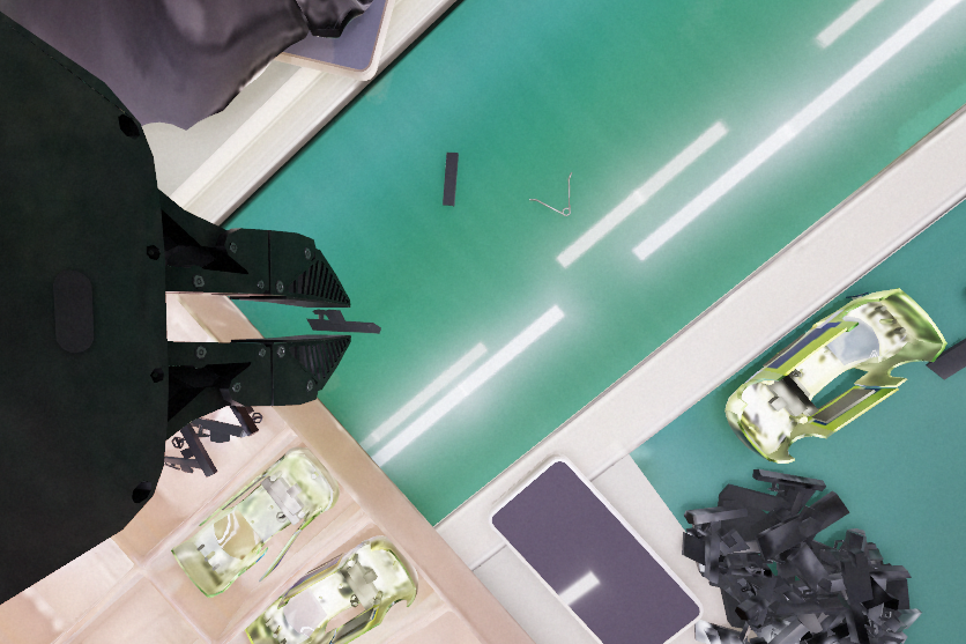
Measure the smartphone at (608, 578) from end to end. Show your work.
Real span ~ 16.3 cm
Opposite edges: (519, 482), (668, 643)
Span in the image = sqrt((668 - 519)**2 + (643 - 482)**2) = 219 px
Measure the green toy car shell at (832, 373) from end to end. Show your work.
Real span ~ 13.8 cm
Opposite edges: (744, 444), (919, 306)
Span in the image = sqrt((919 - 744)**2 + (444 - 306)**2) = 223 px
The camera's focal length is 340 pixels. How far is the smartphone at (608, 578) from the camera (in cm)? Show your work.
Distance = focal length * real span / span in the image = 340 * 16.3 / 219 = 25.3 cm
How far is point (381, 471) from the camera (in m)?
0.268
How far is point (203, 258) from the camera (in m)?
0.106
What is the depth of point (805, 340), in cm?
22.9
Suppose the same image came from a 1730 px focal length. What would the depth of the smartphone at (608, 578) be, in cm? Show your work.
Distance = focal length * real span / span in the image = 1730 * 16.3 / 219 = 128.8 cm
